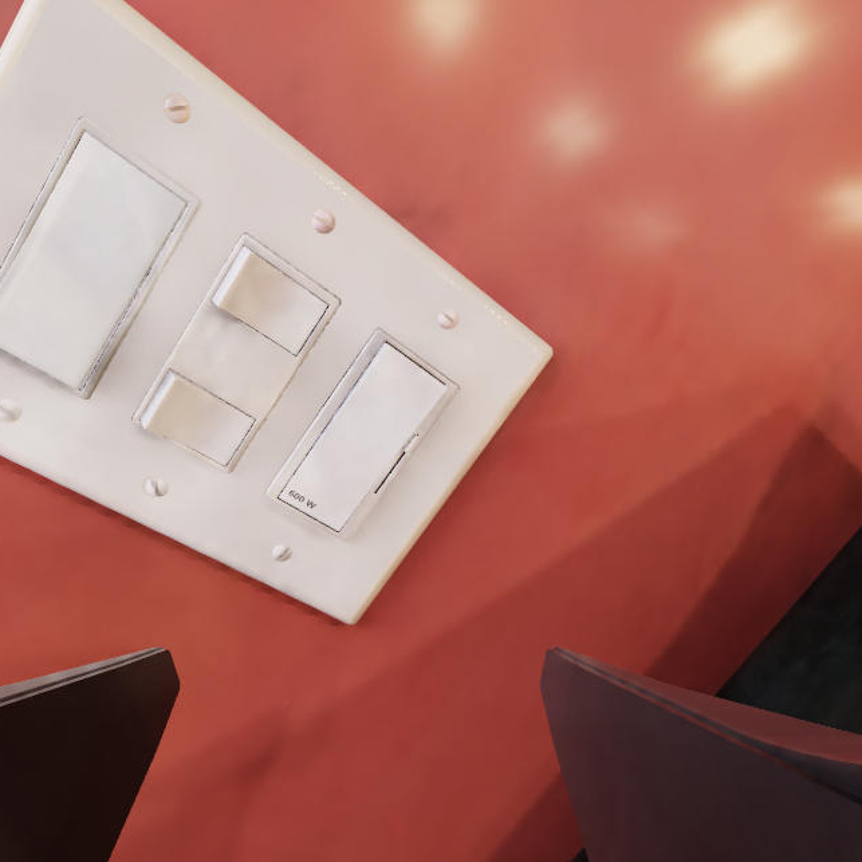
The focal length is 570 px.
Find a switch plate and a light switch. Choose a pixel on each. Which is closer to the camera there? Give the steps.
Switch plate: at (99, 85), depth: about 14.4 cm
Light switch: at (205, 347), depth: about 16.9 cm
Compare the depths: 14.4 < 16.9
Closer to the camera: switch plate
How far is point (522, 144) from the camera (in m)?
0.18
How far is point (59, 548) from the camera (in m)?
0.19
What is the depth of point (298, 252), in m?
0.17
